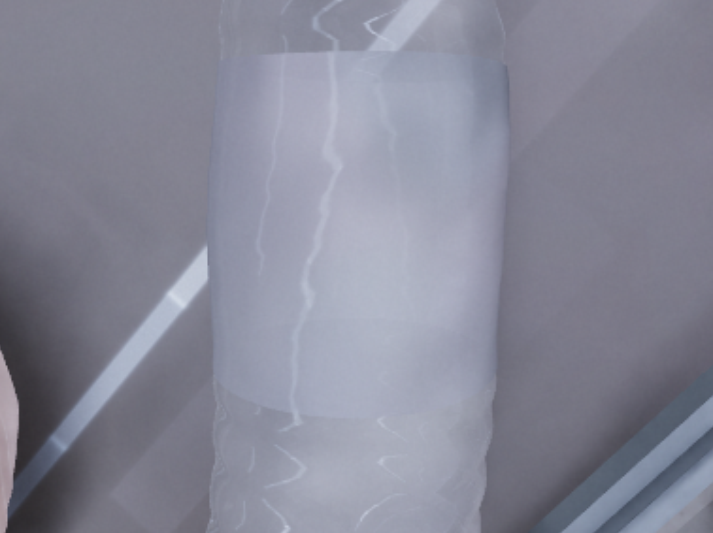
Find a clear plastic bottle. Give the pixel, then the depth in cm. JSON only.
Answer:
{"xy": [389, 321], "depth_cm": 12.6}

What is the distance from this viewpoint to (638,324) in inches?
6.90

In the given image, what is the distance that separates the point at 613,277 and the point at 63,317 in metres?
0.161

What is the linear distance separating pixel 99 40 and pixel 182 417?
0.373 feet

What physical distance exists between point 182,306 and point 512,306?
95 millimetres

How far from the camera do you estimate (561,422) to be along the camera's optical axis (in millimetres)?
185

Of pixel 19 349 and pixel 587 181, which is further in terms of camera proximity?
pixel 19 349

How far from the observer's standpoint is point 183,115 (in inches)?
7.35

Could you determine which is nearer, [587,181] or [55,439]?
[587,181]

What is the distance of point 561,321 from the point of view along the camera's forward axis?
0.179 meters

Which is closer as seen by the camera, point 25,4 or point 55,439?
point 25,4

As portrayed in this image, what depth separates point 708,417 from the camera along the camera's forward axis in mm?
537

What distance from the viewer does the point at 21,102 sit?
0.195m

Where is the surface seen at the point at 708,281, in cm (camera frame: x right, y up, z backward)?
(9.0, -0.4, -17.0)

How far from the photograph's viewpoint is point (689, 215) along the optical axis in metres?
0.167

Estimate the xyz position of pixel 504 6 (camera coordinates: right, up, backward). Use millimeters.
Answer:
(38, 67, -165)

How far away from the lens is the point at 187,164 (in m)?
0.190

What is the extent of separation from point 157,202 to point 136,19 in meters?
0.052
